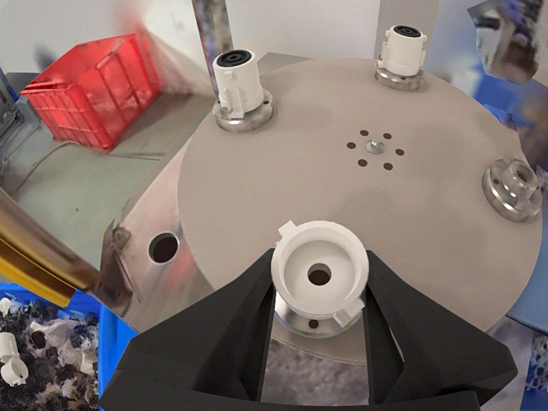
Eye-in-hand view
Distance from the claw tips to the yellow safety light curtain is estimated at 27.4 centimetres.
